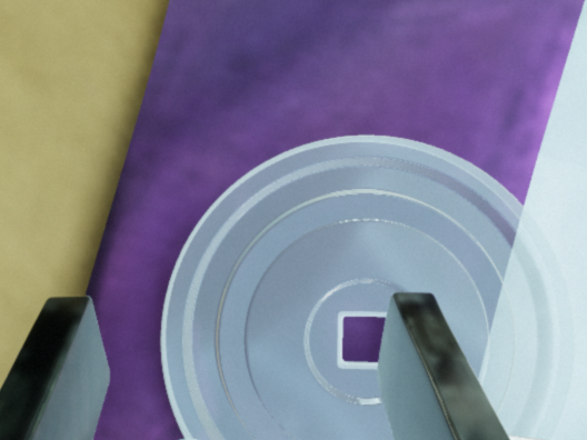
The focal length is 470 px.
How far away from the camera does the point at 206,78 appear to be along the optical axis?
0.12 m

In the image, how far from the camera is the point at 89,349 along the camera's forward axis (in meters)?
0.08

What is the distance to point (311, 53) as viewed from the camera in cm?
12.1

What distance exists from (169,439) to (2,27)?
0.12 m

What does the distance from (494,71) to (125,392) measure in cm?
12.1

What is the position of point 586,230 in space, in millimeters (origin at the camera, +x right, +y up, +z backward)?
(73, -3, -125)

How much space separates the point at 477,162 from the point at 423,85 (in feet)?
0.08

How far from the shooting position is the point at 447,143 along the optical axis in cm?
12.2

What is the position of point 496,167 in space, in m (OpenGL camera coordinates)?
(0.050, 0.013, -0.123)

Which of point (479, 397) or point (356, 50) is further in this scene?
point (356, 50)

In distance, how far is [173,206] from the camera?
0.378ft

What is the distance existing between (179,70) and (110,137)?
1.04 inches

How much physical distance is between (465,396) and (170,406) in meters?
0.08

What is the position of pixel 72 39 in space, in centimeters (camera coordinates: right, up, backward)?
(-6.0, 4.9, -12.3)

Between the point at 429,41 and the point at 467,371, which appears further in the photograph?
the point at 429,41

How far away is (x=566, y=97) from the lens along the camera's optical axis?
123 mm

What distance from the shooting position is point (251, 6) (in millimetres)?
120

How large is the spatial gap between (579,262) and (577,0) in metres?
0.06

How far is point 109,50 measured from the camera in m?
0.12

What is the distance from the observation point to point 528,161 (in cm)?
12.3

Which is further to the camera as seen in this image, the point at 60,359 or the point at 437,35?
the point at 437,35
